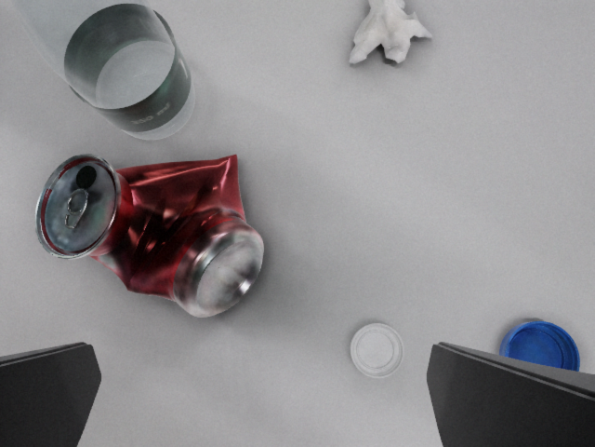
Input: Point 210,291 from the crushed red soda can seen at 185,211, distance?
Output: In the real scene, point 210,291 and the crushed red soda can seen at 185,211 are separated by 1.9 in, point to point.
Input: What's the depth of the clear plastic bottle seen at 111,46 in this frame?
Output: Relative to the camera, the clear plastic bottle seen at 111,46 sits at a depth of 8.9 in.
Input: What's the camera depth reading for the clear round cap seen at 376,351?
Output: The clear round cap seen at 376,351 sits 12.7 in from the camera.
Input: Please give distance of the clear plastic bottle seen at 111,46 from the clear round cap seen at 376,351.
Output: The distance of the clear plastic bottle seen at 111,46 from the clear round cap seen at 376,351 is about 8.4 in.
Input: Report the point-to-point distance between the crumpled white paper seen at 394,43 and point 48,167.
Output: The real-world distance between the crumpled white paper seen at 394,43 and point 48,167 is approximately 9.0 in.
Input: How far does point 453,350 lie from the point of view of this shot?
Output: Measured from the camera, point 453,350 is 4.2 in away.
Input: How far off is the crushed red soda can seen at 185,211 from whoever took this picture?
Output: Seen from the camera, the crushed red soda can seen at 185,211 lies at a depth of 12.4 in.
